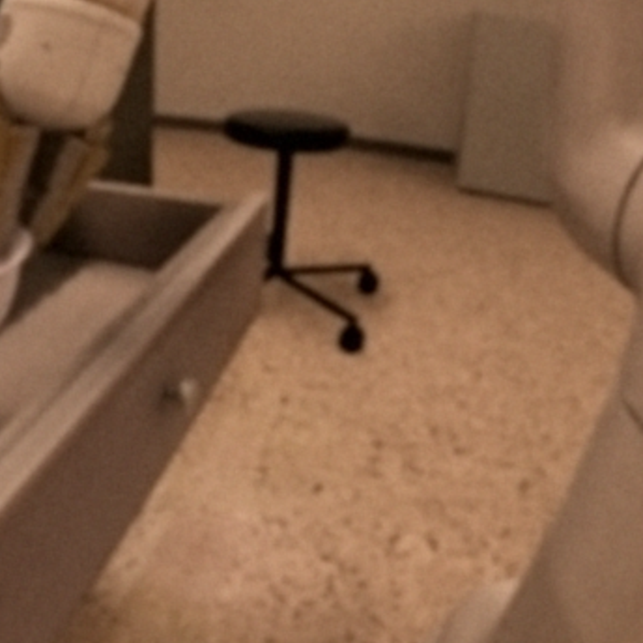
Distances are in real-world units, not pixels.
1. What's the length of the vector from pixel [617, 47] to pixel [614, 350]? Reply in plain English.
Pixel [614, 350] lies at a distance from pixel [617, 47] of about 1630 millimeters.
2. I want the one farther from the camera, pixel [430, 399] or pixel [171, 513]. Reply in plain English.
Between pixel [171, 513] and pixel [430, 399], the one that lies farther from the camera is pixel [430, 399].
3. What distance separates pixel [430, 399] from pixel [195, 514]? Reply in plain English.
Measured in 3D, the distance from pixel [430, 399] to pixel [195, 514] is 667 millimeters.
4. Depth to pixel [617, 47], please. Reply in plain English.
Pixel [617, 47] sits 425 millimeters from the camera.
